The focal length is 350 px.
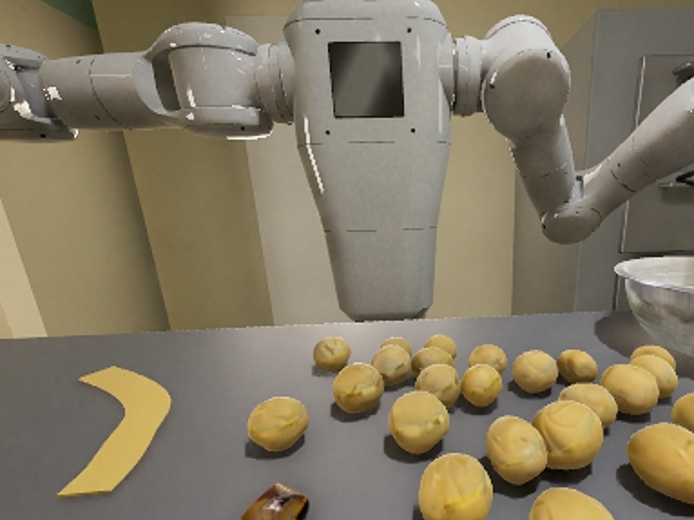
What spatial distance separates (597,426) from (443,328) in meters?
0.245

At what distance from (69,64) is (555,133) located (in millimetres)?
657

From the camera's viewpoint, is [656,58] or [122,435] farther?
[656,58]

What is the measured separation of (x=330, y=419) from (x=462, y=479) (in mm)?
129

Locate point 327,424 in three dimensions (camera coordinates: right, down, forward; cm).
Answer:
(-0.7, 11.6, 24.0)

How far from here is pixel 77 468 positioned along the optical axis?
0.799ft

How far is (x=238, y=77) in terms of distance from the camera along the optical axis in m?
0.519

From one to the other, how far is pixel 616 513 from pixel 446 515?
0.085m

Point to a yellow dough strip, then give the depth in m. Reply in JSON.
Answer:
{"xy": [125, 444], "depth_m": 0.255}

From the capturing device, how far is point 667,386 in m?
0.185

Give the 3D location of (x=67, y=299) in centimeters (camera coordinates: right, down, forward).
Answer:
(-110.1, 20.7, 184.0)

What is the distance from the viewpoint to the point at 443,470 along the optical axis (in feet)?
0.458

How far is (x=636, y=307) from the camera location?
0.271 m

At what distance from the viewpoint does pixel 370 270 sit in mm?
512

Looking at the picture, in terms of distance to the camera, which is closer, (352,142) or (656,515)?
(656,515)

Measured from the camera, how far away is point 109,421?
29.5 centimetres

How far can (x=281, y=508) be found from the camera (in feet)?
0.531

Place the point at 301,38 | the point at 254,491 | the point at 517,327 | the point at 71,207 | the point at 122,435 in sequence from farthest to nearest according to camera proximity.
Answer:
1. the point at 71,207
2. the point at 301,38
3. the point at 517,327
4. the point at 122,435
5. the point at 254,491
